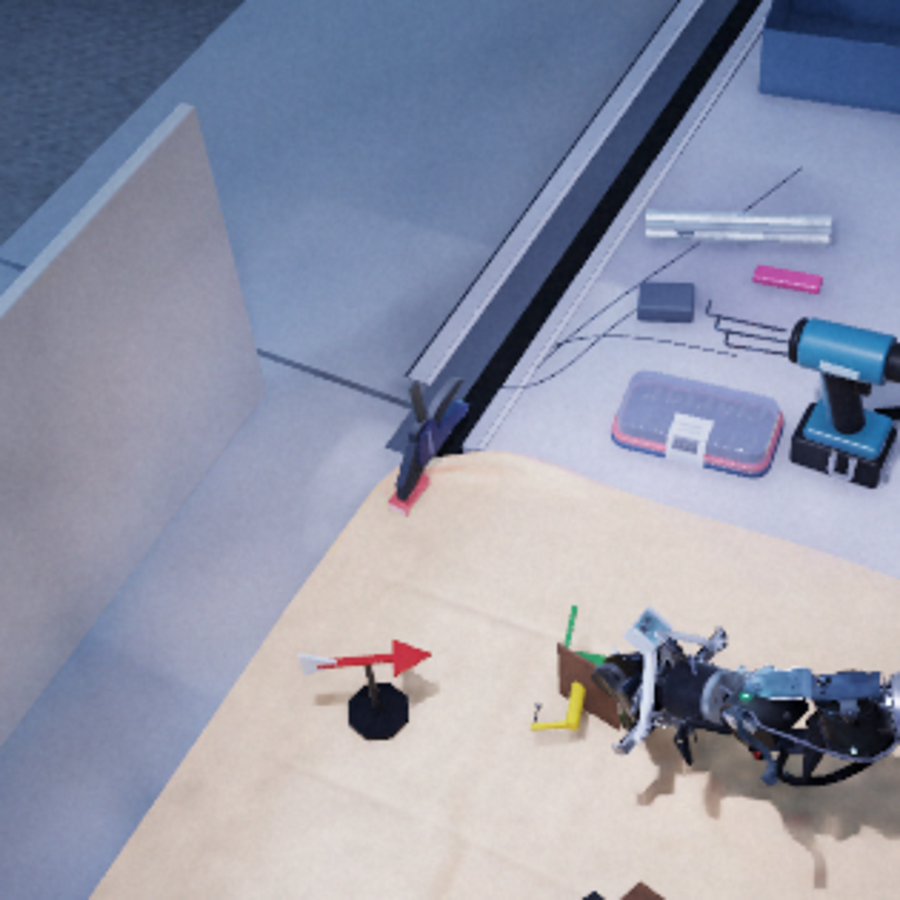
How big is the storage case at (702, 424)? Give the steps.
Physical size ≈ 18.5 cm
Opposite edges: (620, 406), (779, 441)
Apparent size = √((779 - 620)² + (441 - 406)²) = 163 px
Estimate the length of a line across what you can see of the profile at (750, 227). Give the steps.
Physical size ≈ 23.4 cm
Opposite edges: (645, 225), (830, 230)
Apparent size = √((830 - 645)² + (230 - 225)²) = 185 px
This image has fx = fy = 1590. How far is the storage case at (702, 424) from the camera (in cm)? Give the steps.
Distance from the camera = focal length × physical size / apparent size = 1590 × 18.5 / 163 = 180.5 cm
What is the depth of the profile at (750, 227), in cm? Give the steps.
Distance from the camera = focal length × physical size / apparent size = 1590 × 23.4 / 185 = 201.1 cm
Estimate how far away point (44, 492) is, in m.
1.623
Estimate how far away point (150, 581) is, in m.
1.820
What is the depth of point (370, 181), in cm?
225.0
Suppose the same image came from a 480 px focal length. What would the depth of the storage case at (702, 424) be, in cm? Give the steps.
Distance from the camera = focal length × physical size / apparent size = 480 × 18.5 / 163 = 54.5 cm
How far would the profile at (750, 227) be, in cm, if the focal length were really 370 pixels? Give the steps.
Distance from the camera = focal length × physical size / apparent size = 370 × 23.4 / 185 = 46.8 cm
